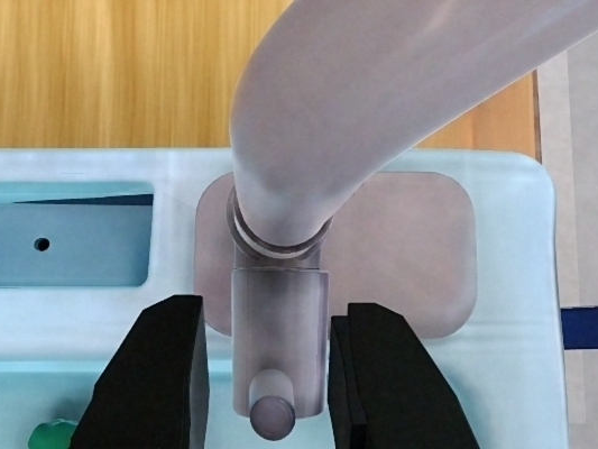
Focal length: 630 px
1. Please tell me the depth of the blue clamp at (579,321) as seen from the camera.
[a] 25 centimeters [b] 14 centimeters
a
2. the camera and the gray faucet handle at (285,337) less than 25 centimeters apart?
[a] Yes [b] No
a
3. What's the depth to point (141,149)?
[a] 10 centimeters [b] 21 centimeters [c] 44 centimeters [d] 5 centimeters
b
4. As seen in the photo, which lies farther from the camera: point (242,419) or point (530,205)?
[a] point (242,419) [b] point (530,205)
a
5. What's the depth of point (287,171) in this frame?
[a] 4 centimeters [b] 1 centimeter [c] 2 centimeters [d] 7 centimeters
d
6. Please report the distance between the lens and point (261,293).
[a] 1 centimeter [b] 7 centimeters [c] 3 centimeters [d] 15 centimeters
d
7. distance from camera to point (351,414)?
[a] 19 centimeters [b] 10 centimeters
b
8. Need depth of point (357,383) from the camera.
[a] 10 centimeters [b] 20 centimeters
a
